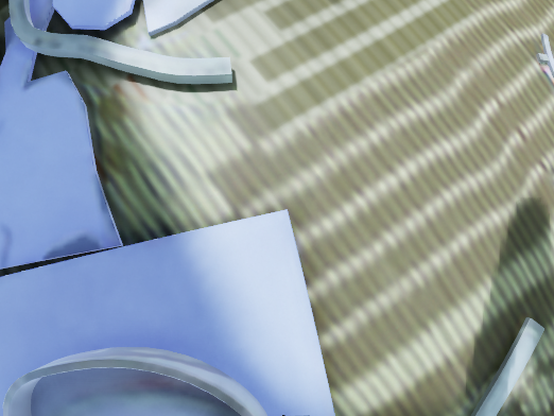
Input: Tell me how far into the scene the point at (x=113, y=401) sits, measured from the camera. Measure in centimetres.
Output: 10.8 centimetres
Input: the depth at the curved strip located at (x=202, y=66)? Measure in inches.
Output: 6.3 inches
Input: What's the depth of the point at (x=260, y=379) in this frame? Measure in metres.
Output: 0.142 metres
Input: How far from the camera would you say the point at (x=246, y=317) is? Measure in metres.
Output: 0.146 metres
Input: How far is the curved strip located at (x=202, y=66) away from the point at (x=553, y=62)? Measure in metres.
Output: 0.182 metres
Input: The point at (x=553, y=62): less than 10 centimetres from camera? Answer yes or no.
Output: no
